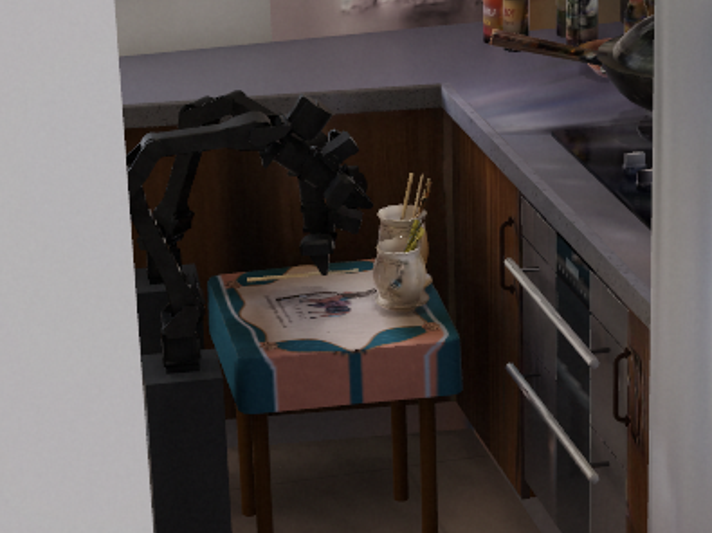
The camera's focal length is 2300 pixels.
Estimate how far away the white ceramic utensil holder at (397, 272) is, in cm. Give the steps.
Real span ≈ 10.0 cm
Edge pixels: (376, 258), (426, 258)
Span in pixels = 426 − 376 = 50 px
Distance from the camera = focal length × real span ÷ span in pixels = 2300 × 10.0 ÷ 50 = 460.0 cm
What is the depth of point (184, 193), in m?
4.52
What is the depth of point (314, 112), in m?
4.04
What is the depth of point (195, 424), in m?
4.17
